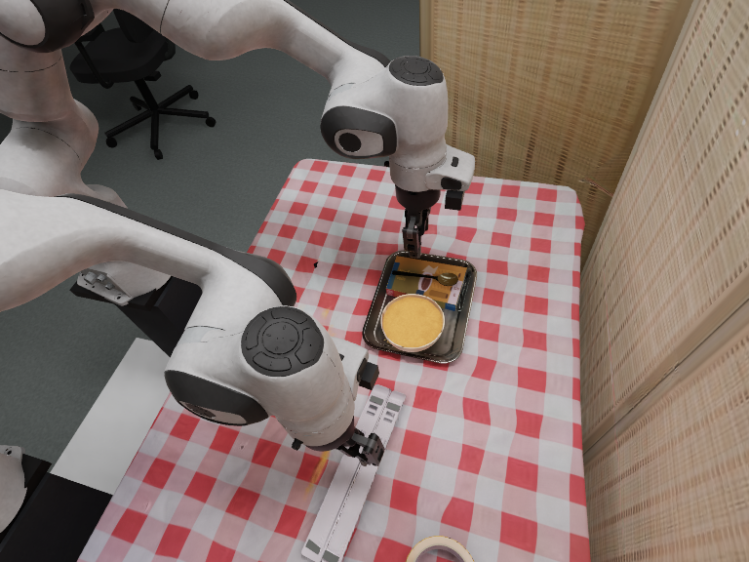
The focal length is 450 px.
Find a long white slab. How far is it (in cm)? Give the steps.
Position in the image: (340, 505)
Edge pixels: (321, 503), (358, 518)
Size in the image = sqrt((358 - 321)^2 + (518 - 503)^2) = 40 px
Real size: about 6.3 cm
Distance from the camera = focal length * real size / size in the image = 450 * 6.3 / 40 = 70.9 cm
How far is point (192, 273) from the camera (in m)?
0.482
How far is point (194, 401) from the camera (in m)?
0.419
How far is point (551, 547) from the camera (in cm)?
66.1
